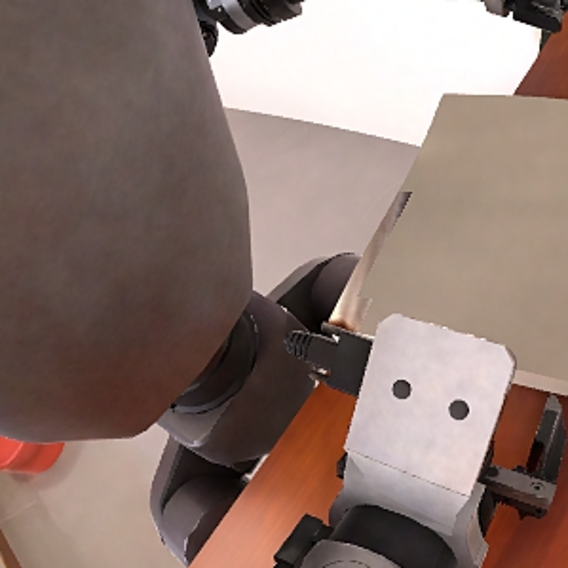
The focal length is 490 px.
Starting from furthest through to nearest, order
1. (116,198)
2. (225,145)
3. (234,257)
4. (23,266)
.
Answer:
(234,257)
(225,145)
(116,198)
(23,266)

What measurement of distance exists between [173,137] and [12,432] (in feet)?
0.479

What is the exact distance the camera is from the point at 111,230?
0.169 m

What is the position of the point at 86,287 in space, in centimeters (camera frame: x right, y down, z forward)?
(-7.4, 0.1, 17.3)

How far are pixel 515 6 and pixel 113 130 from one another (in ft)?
0.792

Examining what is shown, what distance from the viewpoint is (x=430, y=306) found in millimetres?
274

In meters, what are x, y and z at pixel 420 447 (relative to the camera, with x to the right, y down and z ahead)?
(0.042, 0.051, 0.143)

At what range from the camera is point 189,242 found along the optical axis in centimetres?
21.6

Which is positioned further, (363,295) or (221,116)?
(363,295)

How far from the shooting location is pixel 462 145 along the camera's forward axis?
1.094 ft

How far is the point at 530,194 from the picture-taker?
0.286 meters

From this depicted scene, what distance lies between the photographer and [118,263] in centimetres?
18.1

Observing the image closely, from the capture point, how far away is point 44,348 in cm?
17.0

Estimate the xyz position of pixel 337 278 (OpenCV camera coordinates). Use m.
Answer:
(0.045, -0.005, 0.411)

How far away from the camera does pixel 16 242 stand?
13.5cm

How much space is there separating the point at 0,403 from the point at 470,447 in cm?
17.5

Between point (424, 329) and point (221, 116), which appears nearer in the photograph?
point (424, 329)

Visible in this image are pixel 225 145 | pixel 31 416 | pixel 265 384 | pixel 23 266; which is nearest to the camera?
pixel 23 266

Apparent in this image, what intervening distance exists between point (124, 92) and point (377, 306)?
196 mm

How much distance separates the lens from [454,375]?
13.9cm

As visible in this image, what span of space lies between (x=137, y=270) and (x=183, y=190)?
0.037 m

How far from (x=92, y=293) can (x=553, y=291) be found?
23.5cm

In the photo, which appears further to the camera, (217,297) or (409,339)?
(217,297)
